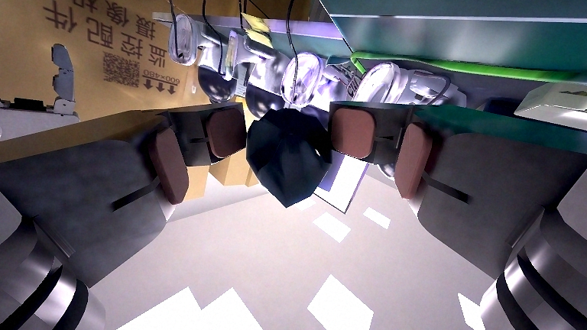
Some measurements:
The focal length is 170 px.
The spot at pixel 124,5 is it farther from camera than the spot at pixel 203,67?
yes
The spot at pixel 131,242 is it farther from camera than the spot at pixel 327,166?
no
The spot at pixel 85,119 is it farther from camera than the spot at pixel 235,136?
yes
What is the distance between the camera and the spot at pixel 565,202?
~28 mm
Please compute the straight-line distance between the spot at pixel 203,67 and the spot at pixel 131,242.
~497 mm
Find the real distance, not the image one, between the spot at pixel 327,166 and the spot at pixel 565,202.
~92 mm
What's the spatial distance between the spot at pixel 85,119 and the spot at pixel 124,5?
~427 mm
